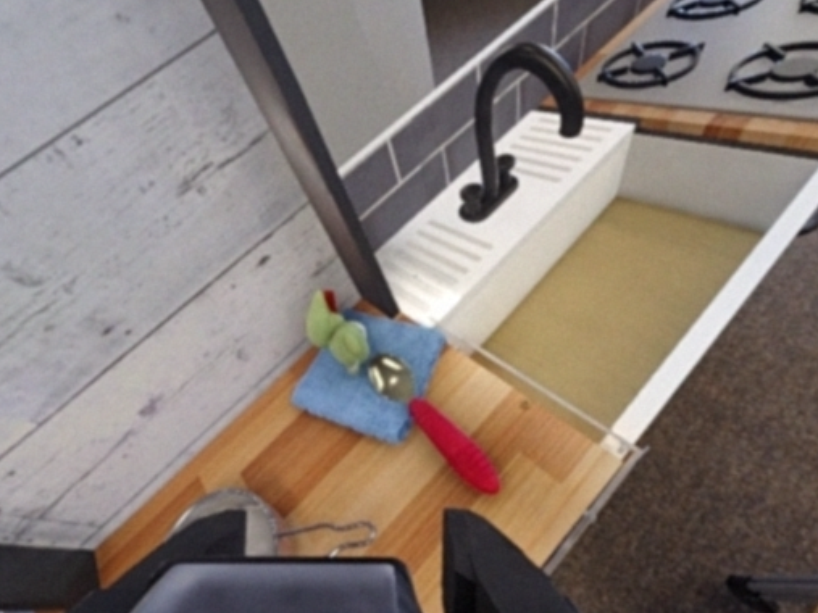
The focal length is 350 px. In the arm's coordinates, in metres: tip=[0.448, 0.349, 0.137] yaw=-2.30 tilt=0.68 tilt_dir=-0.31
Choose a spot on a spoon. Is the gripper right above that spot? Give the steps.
Spoon: pixel (476, 470)
Spot straight below the gripper: (433, 559)
Error right in the picture ≈ 0.035 m
Error up in the picture ≈ 0.048 m
Picture right, in the arm's axes = (cos(yaw), sin(yaw)) = (cos(-2.30), sin(-2.30)) = (-0.666, -0.746)
Picture up, in the arm's axes = (-sin(yaw), cos(yaw)) = (0.746, -0.666)
Move = error right × picture right + error up × picture up = 0.035 × (-0.666, -0.746) + 0.048 × (0.746, -0.666) = (0.012, -0.058) m
Target = tip + move = (0.448, 0.349) + (0.012, -0.058) = (0.460, 0.291) m
Distance to move = √(0.012² + (-0.058)²) = 0.059 m
Lined up (within 0.02 m)? 0.059 ≥ 0.02, so no
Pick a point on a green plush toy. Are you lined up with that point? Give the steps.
Green plush toy: pixel (321, 312)
Spot straight below the gripper: (433, 559)
Error right in the picture ≈ -0.062 m
Error up in the picture ≈ 0.166 m
Picture right, in the arm's axes = (cos(yaw), sin(yaw)) = (cos(-2.30), sin(-2.30)) = (-0.666, -0.746)
Picture up, in the arm's axes = (-sin(yaw), cos(yaw)) = (0.746, -0.666)
Move = error right × picture right + error up × picture up = -0.062 × (-0.666, -0.746) + 0.166 × (0.746, -0.666) = (0.165, -0.064) m
Target = tip + move = (0.448, 0.349) + (0.165, -0.064) = (0.613, 0.285) m
Distance to move = √(0.165² + (-0.064)²) = 0.177 m
Lined up (within 0.02 m)? 0.177 ≥ 0.02, so no
